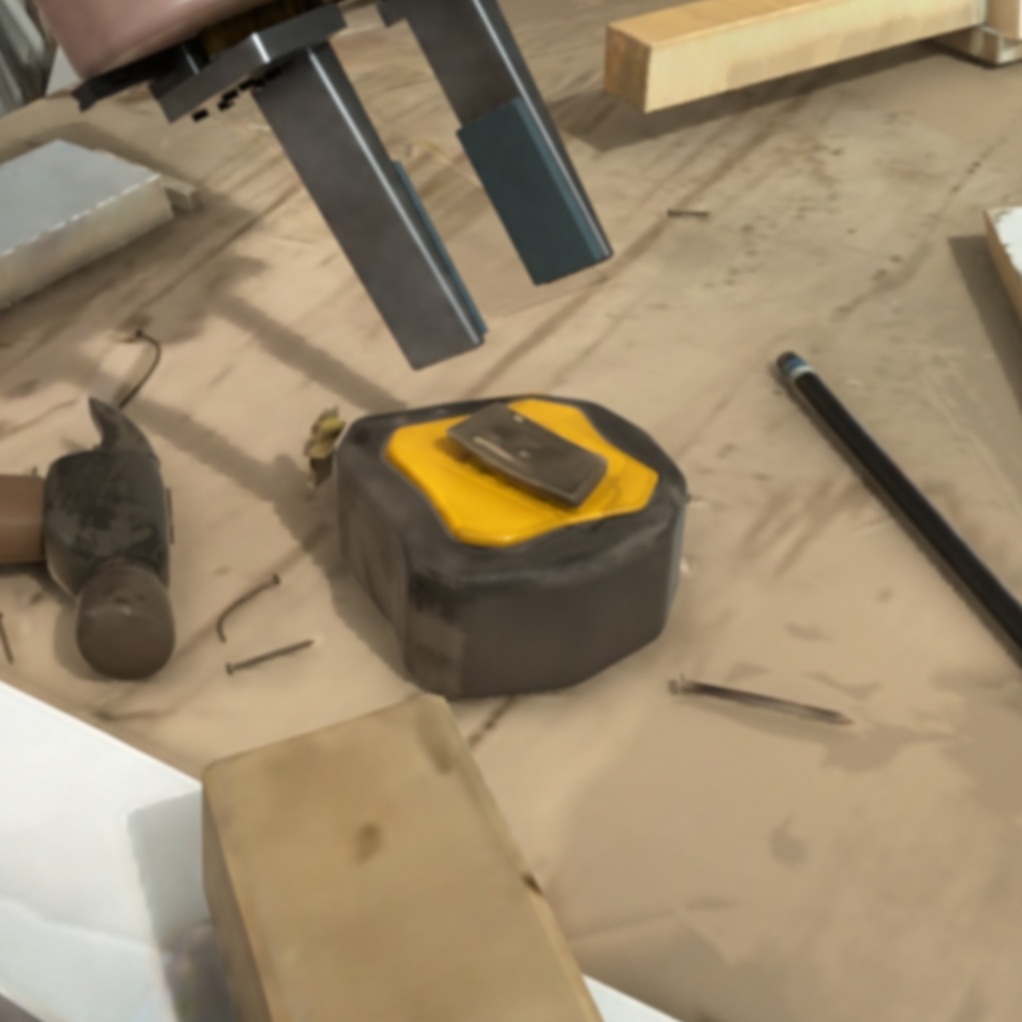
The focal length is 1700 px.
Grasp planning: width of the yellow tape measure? 8.7 cm
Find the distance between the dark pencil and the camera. 42.2 cm
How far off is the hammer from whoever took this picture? 42.9 cm
